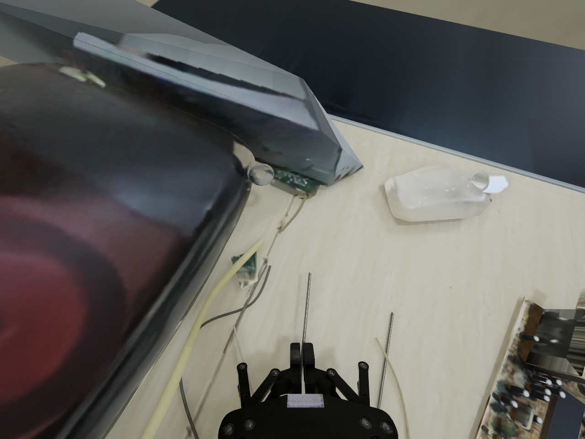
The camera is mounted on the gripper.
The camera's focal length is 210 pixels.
Input: How far from the thin silver metal rod at (304, 339) is the pale yellow cable at (166, 400)? Answer in centimeters. Tell me briefly.
Output: Looks like 10.2 centimeters.
Input: Out of the thin silver metal rod at (304, 339) and the translucent plastic bottle at (421, 190), which one is the farther away? Answer in a sentence.
Output: I think the translucent plastic bottle.
